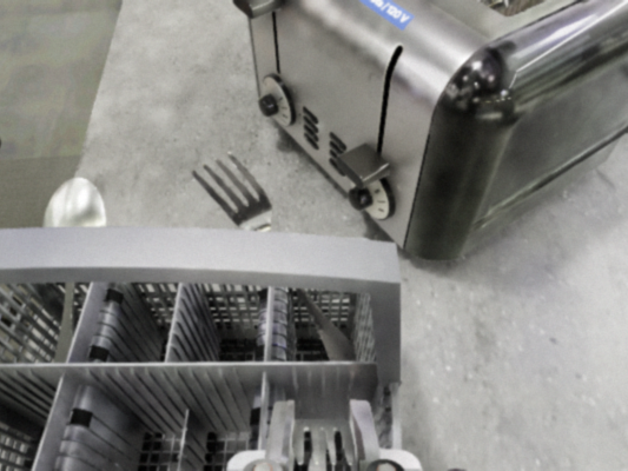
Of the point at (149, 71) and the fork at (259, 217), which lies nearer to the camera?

The fork at (259, 217)

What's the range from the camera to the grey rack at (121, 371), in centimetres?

24.2 centimetres

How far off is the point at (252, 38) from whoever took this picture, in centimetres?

45.5 centimetres

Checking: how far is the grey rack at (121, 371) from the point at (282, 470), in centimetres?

13.1 centimetres

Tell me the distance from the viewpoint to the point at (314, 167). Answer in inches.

18.9 inches

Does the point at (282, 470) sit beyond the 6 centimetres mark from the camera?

Yes

